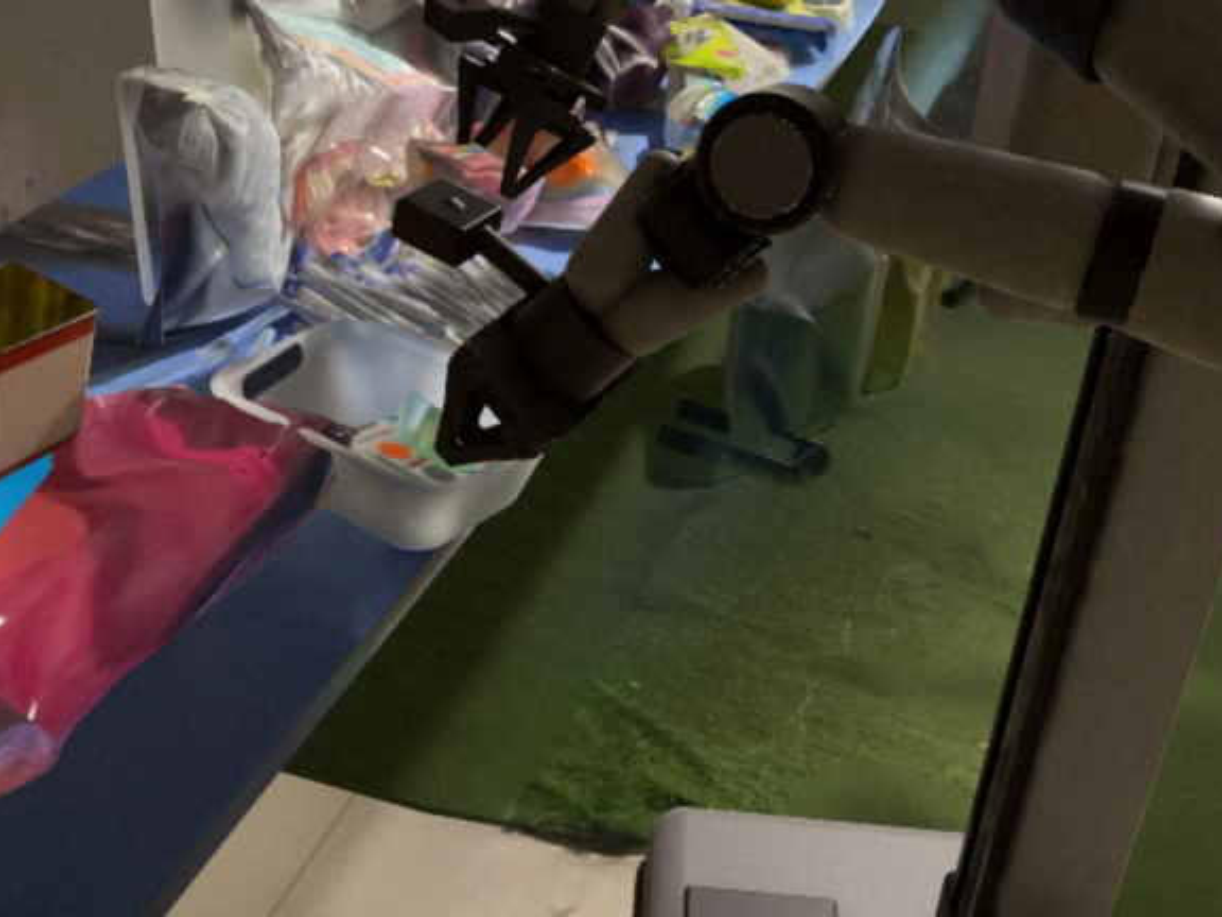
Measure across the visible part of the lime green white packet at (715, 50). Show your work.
Real size ≈ 14.6 cm
Edges: (668, 33), (785, 76)
Apparent size = √((785 - 668)² + (76 - 33)²) = 125 px
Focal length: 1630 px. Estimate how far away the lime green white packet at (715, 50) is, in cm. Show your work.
Depth = focal length · real size / apparent size = 1630 · 14.6 / 125 = 190.4 cm
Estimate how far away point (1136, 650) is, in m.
1.25
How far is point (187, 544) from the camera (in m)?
1.00
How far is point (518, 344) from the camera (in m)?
0.81
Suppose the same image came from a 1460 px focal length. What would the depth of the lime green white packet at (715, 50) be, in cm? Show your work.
Depth = focal length · real size / apparent size = 1460 · 14.6 / 125 = 170.5 cm
